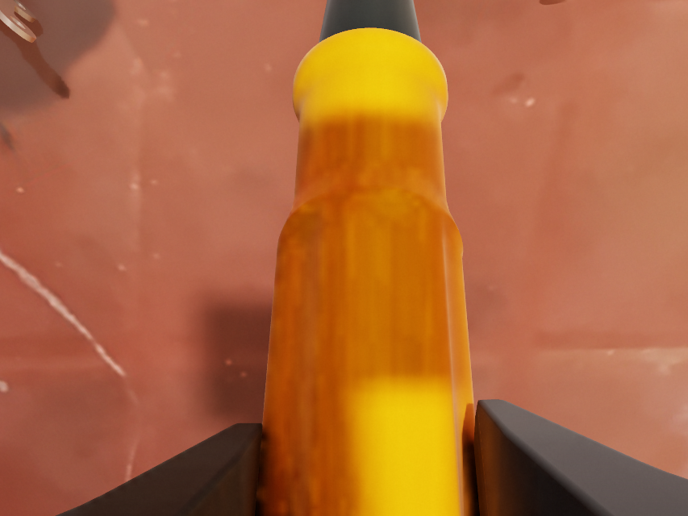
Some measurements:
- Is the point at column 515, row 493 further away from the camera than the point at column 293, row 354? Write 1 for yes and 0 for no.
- 0
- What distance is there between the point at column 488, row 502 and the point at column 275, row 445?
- Roughly 2.0cm
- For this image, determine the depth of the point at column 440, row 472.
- Roughly 8.0cm
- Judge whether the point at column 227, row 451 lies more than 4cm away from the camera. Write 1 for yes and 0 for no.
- 1
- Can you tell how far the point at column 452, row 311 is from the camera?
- Roughly 9.8cm
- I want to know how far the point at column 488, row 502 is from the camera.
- Roughly 7.9cm
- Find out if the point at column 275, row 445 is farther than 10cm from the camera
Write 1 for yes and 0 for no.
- 0
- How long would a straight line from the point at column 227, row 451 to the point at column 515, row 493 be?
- Roughly 2.3cm
